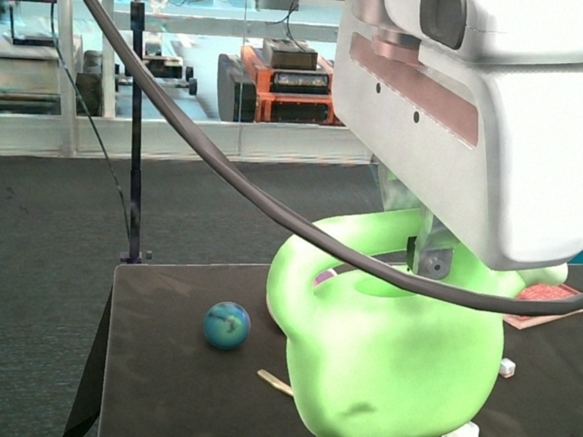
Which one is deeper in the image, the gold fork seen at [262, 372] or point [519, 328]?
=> Point [519, 328].
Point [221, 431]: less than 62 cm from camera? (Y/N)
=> N.
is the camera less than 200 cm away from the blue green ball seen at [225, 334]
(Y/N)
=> Y.
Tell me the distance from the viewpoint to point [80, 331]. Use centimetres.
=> About 196.0 cm.
